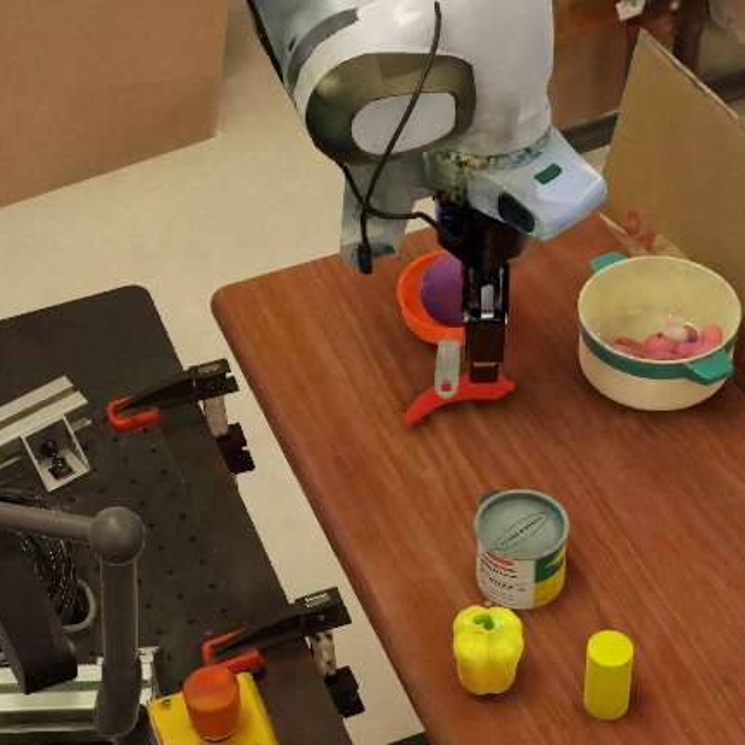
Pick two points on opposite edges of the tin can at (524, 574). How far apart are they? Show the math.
True span ~ 6.2 cm
Edge pixels: (476, 572), (563, 577)
Span in the image = sqrt((563 - 476)**2 + (577 - 572)**2) = 87 px
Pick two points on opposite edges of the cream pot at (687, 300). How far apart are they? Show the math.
True span ~ 11.8 cm
Edge pixels: (579, 326), (735, 339)
Span in the image = sqrt((735 - 579)**2 + (339 - 326)**2) = 157 px
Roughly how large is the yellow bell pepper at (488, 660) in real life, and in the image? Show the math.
True span ~ 5.7 cm
Edge pixels: (488, 609), (488, 692)
Span in the image = 692 - 609 = 83 px
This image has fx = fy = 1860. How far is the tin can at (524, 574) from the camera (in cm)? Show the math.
Distance from the camera = focal length * true span / span in the image = 1860 * 6.2 / 87 = 132.6 cm
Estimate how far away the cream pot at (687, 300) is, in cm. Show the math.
Distance from the camera = focal length * true span / span in the image = 1860 * 11.8 / 157 = 139.8 cm
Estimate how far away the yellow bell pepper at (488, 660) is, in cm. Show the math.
Distance from the camera = focal length * true span / span in the image = 1860 * 5.7 / 83 = 127.7 cm
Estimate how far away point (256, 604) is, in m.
1.391
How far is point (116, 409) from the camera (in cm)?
151.2
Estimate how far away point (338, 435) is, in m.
1.448
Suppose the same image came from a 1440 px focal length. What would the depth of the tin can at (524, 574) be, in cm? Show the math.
Distance from the camera = focal length * true span / span in the image = 1440 * 6.2 / 87 = 102.6 cm
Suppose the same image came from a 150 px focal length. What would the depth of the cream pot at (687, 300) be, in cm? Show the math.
Distance from the camera = focal length * true span / span in the image = 150 * 11.8 / 157 = 11.3 cm
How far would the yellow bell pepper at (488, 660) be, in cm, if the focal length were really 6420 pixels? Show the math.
Distance from the camera = focal length * true span / span in the image = 6420 * 5.7 / 83 = 440.9 cm
